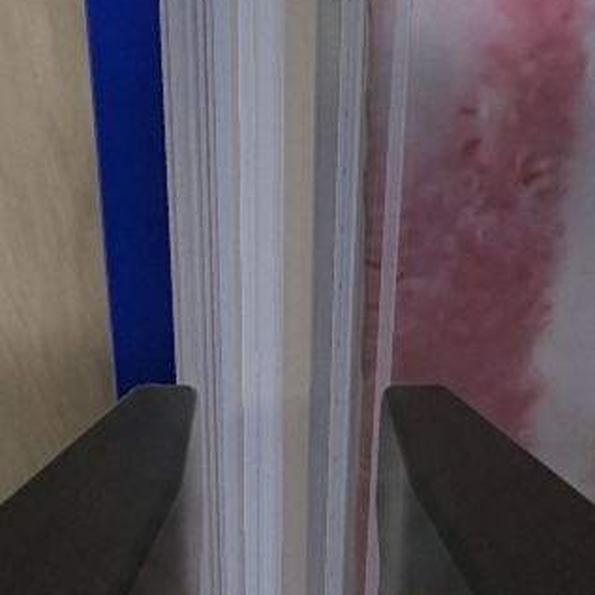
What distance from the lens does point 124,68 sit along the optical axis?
0.115 metres

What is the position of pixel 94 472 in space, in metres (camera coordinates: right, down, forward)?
(-0.011, 0.009, 0.059)

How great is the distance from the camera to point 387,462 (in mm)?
70

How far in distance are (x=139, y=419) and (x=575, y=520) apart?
0.026 meters

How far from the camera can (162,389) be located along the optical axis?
0.234 feet

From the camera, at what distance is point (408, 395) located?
0.232ft

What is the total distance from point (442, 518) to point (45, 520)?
19 mm

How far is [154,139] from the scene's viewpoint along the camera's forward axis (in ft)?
0.392

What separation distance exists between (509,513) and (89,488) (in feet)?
0.069

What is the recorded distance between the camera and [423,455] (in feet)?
0.203

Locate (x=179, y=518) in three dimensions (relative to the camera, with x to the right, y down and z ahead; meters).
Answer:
(-0.006, 0.012, 0.059)

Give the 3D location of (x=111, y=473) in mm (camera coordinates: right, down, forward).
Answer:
(-10, 9, 59)

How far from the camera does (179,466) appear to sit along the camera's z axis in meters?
0.060

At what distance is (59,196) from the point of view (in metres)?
0.146

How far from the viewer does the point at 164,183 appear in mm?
122

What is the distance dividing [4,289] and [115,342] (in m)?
0.032
